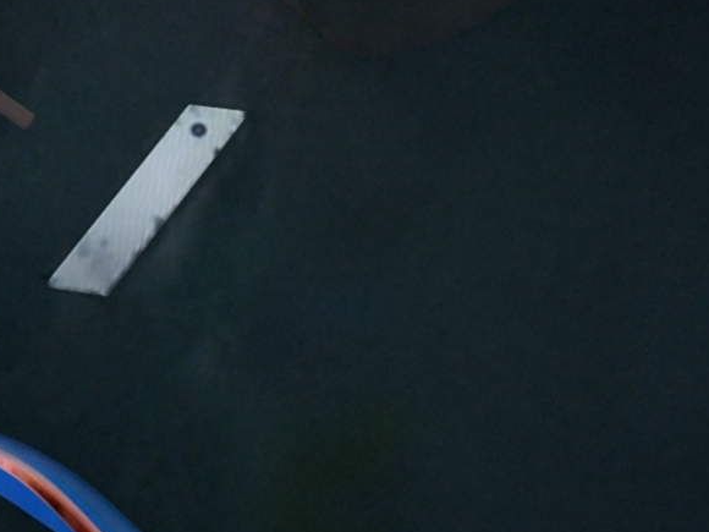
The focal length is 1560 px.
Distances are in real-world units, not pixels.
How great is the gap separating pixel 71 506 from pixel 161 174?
116 mm

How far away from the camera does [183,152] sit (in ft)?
1.671

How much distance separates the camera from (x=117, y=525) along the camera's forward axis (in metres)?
0.452

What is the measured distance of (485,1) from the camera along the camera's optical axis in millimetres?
527

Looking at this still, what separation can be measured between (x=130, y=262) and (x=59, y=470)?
7.3 centimetres

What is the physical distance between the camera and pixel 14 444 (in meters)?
0.459

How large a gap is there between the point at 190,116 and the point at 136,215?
4.0 cm

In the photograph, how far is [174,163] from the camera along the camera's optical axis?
50.8cm

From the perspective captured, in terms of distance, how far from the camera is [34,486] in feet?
1.475

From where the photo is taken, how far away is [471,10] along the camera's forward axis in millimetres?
526

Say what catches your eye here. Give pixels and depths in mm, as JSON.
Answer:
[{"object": "silver utility blade", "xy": [176, 164], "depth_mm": 507}, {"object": "pliers", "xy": [70, 517], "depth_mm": 447}]

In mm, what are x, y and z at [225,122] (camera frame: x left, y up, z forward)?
(43, 47, 515)

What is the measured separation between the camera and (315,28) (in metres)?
0.530

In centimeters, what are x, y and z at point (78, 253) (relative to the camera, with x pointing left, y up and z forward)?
(8.8, 0.4, 49.3)
